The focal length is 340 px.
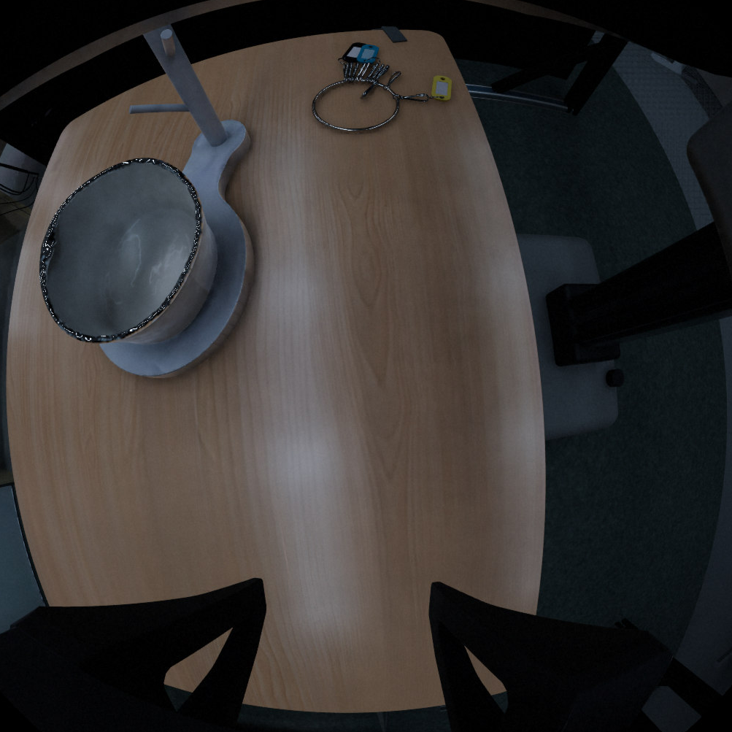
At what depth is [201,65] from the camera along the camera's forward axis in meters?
0.29

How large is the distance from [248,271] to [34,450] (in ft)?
1.11

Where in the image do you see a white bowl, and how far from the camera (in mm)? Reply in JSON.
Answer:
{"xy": [136, 217], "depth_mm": 222}

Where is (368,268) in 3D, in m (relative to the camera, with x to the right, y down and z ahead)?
(0.002, -0.076, 0.255)

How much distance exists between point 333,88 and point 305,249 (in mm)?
205

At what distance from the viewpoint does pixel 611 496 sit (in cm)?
81.1

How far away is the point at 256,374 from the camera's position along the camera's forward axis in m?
0.25

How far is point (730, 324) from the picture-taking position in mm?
860

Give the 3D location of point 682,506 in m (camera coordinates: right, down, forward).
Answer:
(1.207, 0.536, 0.800)

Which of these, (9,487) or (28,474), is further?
(9,487)

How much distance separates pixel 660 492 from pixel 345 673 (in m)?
1.22

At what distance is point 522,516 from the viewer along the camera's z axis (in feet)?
0.77

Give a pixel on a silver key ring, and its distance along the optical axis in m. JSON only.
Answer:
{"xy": [442, 87], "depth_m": 0.270}

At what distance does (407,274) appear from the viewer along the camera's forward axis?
254 millimetres

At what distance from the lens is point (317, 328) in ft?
0.82

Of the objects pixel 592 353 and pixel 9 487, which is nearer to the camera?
pixel 592 353

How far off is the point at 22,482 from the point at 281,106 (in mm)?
536

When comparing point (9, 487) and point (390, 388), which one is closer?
point (390, 388)

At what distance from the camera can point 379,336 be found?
0.25 metres
